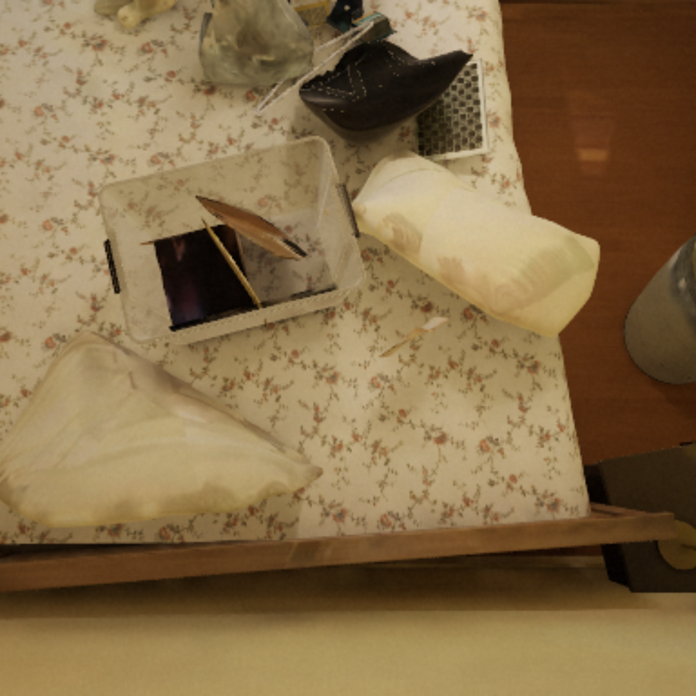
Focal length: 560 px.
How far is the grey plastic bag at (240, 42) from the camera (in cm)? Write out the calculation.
Real span ≈ 32.6 cm
Edges: (197, 42), (313, 42)
Apparent span = 313 - 197 = 116 px
Distance from the camera = focal length · real span / apparent span = 560 · 32.6 / 116 = 157.4 cm
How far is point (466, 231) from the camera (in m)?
1.305
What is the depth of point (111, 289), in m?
1.502
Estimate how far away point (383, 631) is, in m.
1.130
